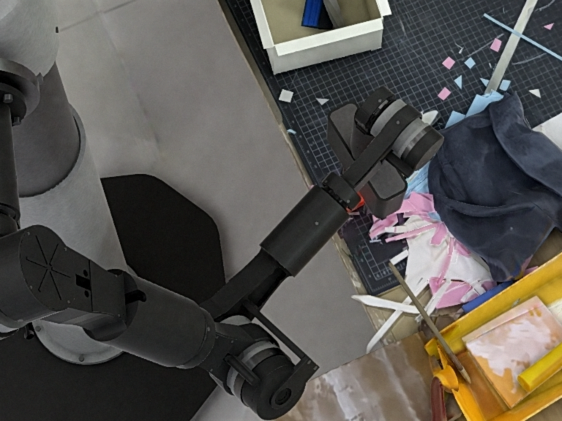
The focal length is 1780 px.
Input: What's the camera's distance to the thin brush at <394, 272>? Measure in metres. No need to be exact. Use a full sentence.
Output: From the viewpoint of this photo, the thin brush at <394, 272> is 2.4 metres away.
Input: Is it more than 6 metres from the camera to the surface at <560, 262>? Yes or no?
Output: no
Input: camera distance: the surface at <421, 403> less than the surface at <120, 348>? Yes or no?
Output: no
Input: How far from the camera would you say the dark blue cloth at <476, 190> is? Measure in metres. No need to be exact. Use a full sentence.
Output: Seen from the camera, the dark blue cloth at <476, 190> lies at a depth of 2.5 metres.
Input: Distance of the surface at <462, 289> from the lens? Measure in metres. No need to be exact. Use a full sentence.
Output: The distance from the camera to the surface at <462, 289> is 2.5 metres.
Input: Tell me how far into the scene the yellow roller handle at <551, 359> sits, measured from the camera. Measure in metres. No need to be exact. Use a full sentence.
Output: The yellow roller handle at <551, 359> sits 2.4 metres from the camera.
Input: I'd like the distance from the camera to the surface at <352, 248>. Measure in metres. No need to be exact. Use a full sentence.
Output: Along the camera's viewing axis, the surface at <352, 248> is 2.5 metres out.
Input: How far apart, point to point, are the dark blue cloth at <476, 190> and the yellow roller handle at <551, 359>? Measure in metres. No need to be exact. Use a full sentence.
Output: The distance from the dark blue cloth at <476, 190> to the yellow roller handle at <551, 359> is 0.3 metres.
